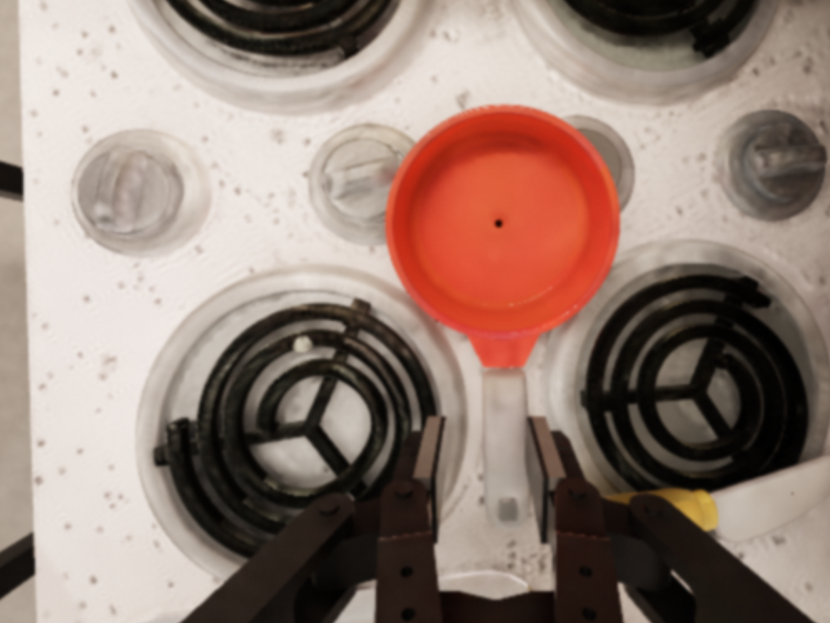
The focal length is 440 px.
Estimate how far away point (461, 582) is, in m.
0.189
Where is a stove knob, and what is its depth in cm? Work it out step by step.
Pixel: (149, 182)
Endpoints: (115, 235), (143, 152)
Apparent size = √((143 − 115)² + (235 − 152)²) = 88 px
Real size ≈ 3.5 cm
Distance = focal length × real size ÷ apparent size = 440 × 3.5 ÷ 88 = 17.5 cm
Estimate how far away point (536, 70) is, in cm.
20.6
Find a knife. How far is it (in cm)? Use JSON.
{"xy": [817, 476], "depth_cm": 18.5}
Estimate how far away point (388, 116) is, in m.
0.198
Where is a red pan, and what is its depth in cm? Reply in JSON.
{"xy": [443, 217], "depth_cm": 18.9}
